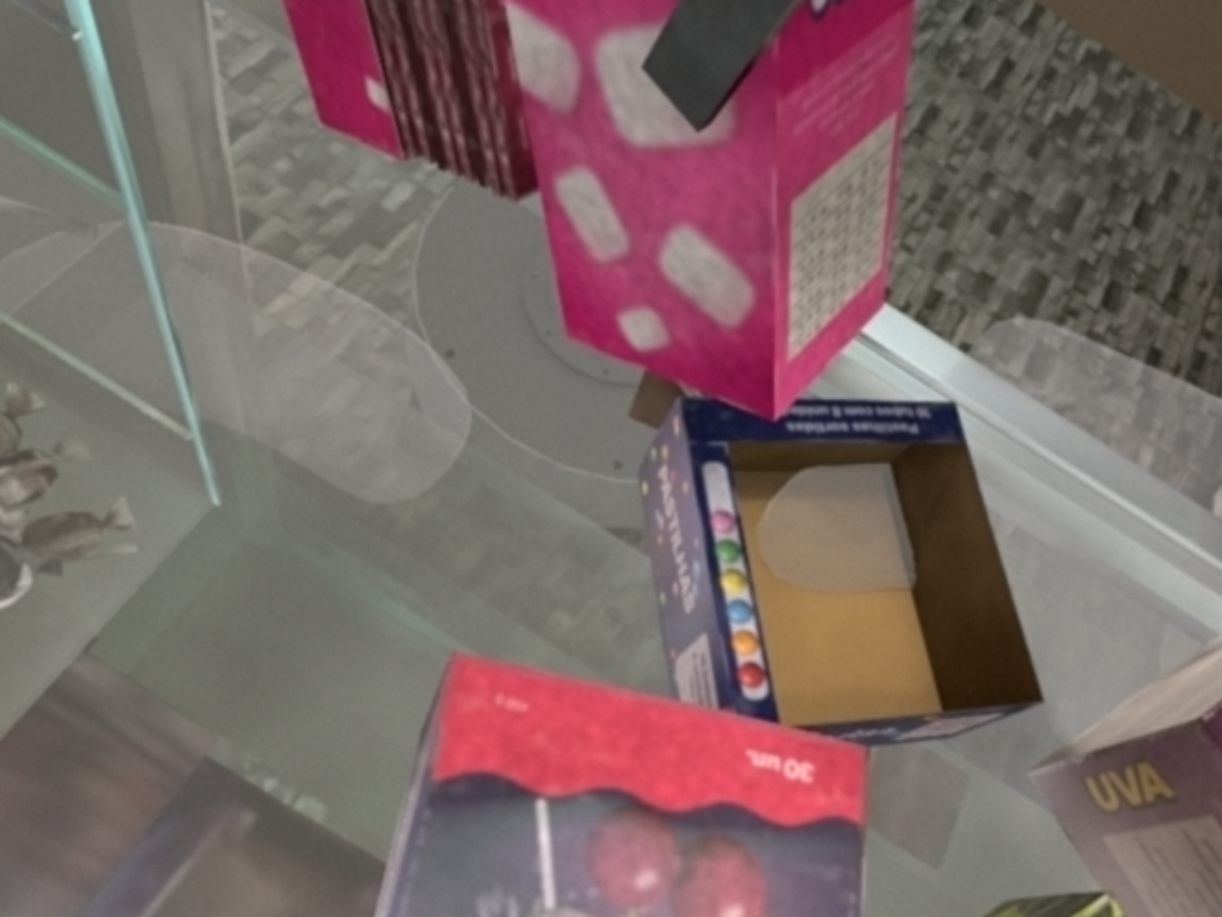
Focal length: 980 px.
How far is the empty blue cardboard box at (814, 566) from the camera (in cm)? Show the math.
True size ≈ 13.1 cm
Edges: (654, 590), (996, 540)
Size in the image = sqrt((996 - 654)^2 + (590 - 540)^2) = 346 px
Distance = focal length * true size / size in the image = 980 * 13.1 / 346 = 37.1 cm
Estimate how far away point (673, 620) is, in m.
0.365
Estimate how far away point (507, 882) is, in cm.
23.0
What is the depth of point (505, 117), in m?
0.289
